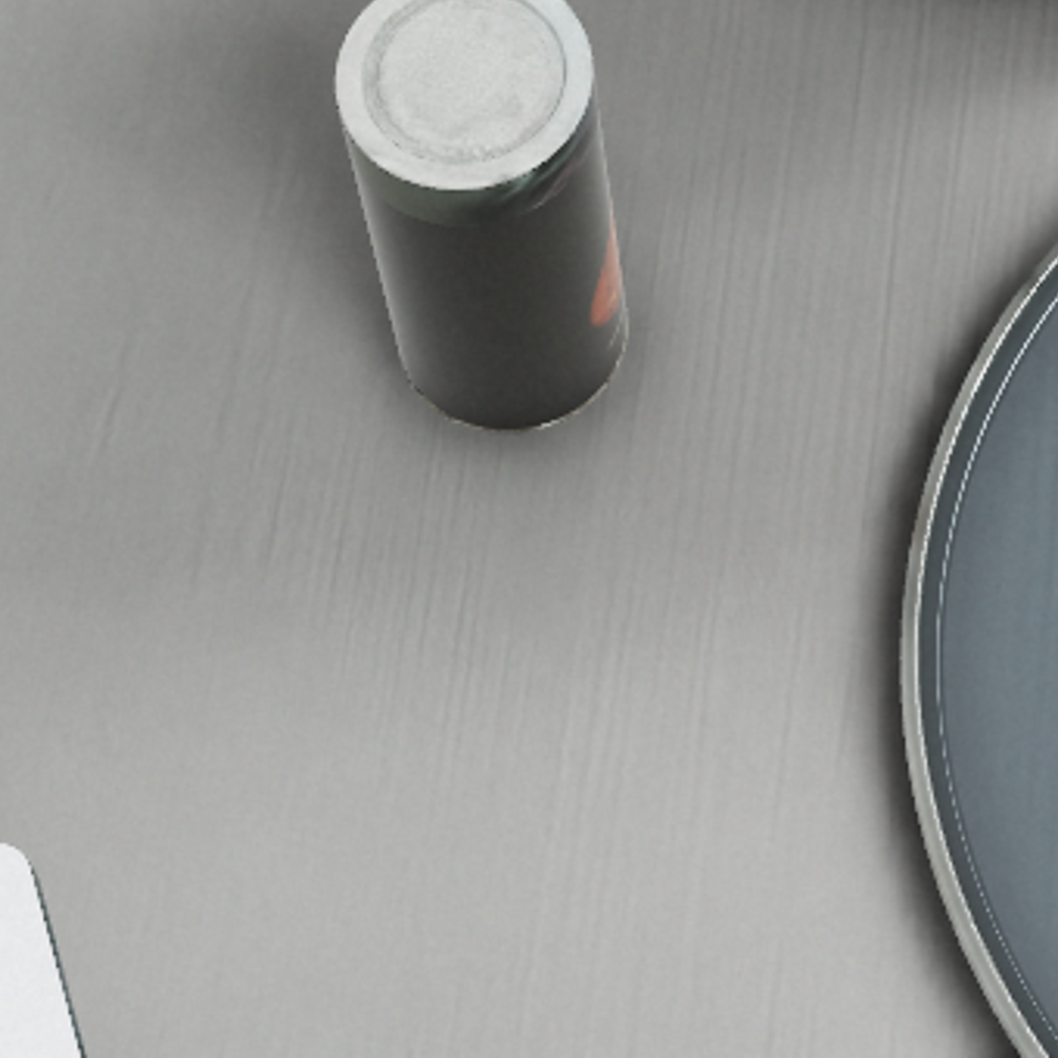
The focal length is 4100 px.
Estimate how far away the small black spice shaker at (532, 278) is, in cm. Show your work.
Real span ≈ 3.9 cm
Opposite edges: (389, 308), (618, 261)
Span in pixels = √((618 - 389)² + (308 - 261)²) = 234 px
Distance from the camera = focal length × real span / span in pixels = 4100 × 3.9 / 234 = 68.3 cm
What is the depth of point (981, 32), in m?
0.747
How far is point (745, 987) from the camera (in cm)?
66.2
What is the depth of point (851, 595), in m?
0.695
